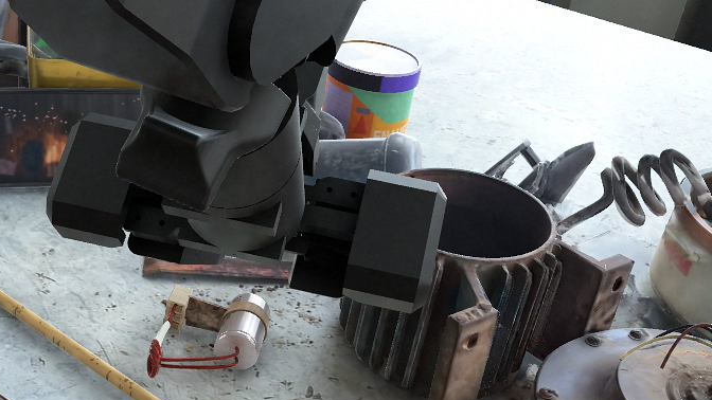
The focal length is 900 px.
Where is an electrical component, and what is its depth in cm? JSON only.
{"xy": [243, 320], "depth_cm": 57.8}
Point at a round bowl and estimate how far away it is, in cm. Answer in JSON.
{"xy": [690, 248], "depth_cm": 65.9}
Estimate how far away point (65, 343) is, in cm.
56.5
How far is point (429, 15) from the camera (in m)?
1.34
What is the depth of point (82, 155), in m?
0.43
